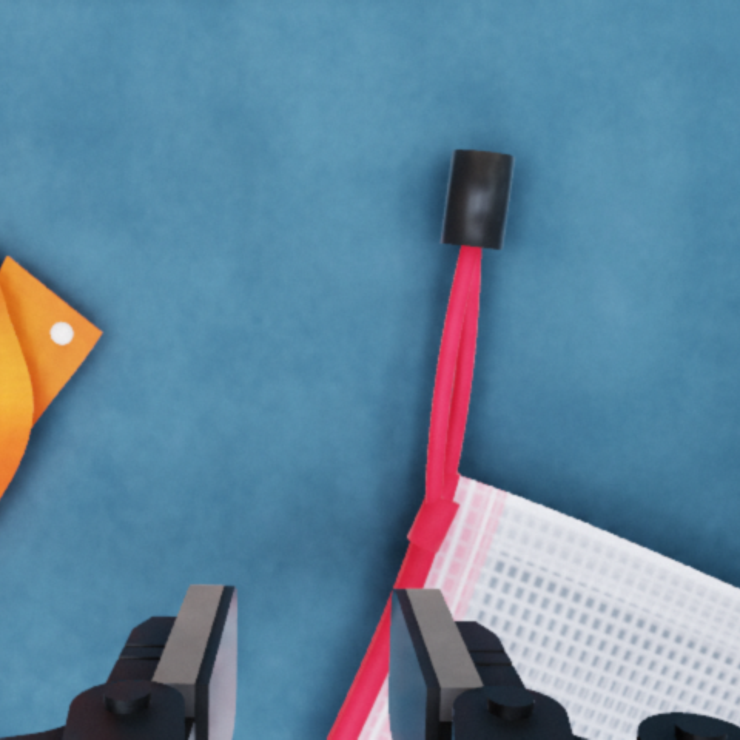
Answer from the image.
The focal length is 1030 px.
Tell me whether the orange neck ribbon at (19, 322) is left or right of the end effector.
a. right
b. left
b
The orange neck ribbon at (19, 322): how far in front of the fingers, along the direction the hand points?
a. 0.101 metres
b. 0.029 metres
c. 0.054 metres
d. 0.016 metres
c
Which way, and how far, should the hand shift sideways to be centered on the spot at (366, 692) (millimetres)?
Right 10 millimetres
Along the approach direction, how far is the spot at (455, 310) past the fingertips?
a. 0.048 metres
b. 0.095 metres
a
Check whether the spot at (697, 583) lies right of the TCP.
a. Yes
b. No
a
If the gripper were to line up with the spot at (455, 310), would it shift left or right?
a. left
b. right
b
